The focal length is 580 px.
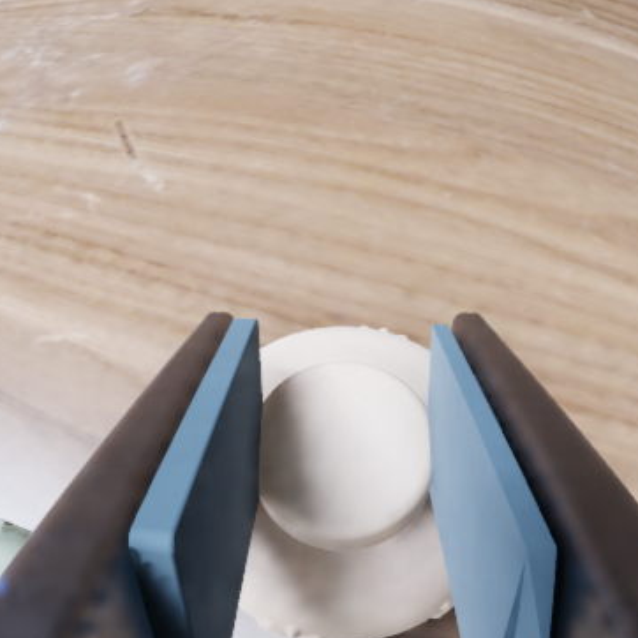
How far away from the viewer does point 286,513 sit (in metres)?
0.069

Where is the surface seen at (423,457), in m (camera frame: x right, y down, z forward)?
(0.013, 0.017, 0.071)

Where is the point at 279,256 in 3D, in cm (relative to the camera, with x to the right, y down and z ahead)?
(-0.9, -1.5, 13.6)

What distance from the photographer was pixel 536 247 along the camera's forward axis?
0.135m

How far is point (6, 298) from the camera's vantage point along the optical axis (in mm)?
134

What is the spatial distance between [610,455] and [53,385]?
0.396 ft

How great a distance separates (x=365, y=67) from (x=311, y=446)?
0.143 meters

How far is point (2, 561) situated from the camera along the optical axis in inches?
3.30

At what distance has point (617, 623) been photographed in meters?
0.025

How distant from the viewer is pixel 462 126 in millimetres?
159

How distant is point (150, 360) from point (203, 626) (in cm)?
9.0

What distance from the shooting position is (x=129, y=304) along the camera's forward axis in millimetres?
131

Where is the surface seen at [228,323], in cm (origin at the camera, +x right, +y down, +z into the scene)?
(-1.1, 0.1, 7.1)

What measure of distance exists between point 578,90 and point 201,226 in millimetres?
129

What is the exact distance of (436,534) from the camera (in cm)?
7.4

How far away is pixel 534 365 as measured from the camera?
119 millimetres
